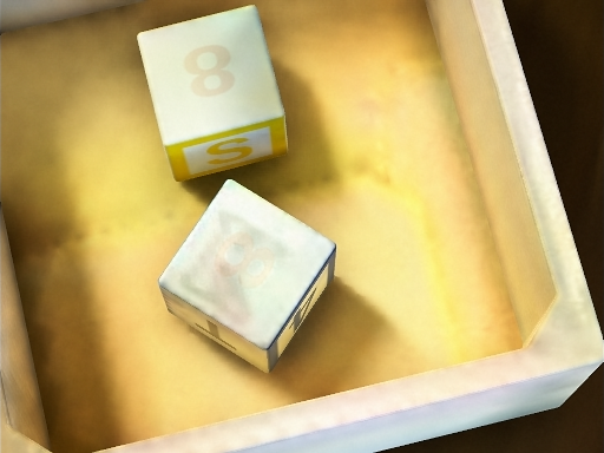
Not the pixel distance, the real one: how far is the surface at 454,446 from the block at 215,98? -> 10 centimetres.
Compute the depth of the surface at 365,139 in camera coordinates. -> 40 centimetres.
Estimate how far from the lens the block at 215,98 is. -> 37 centimetres.
